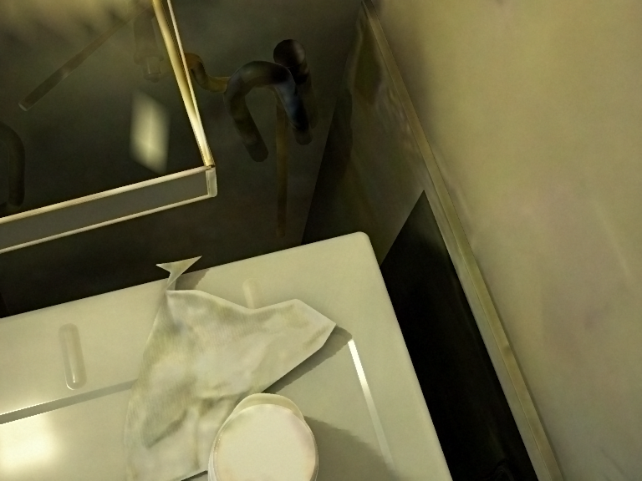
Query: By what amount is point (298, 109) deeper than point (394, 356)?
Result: 20.0 centimeters
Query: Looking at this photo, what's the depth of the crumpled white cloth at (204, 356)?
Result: 62.6 centimeters
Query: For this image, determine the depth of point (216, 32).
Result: 81.9 centimeters
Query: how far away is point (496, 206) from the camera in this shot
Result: 67.4 centimeters
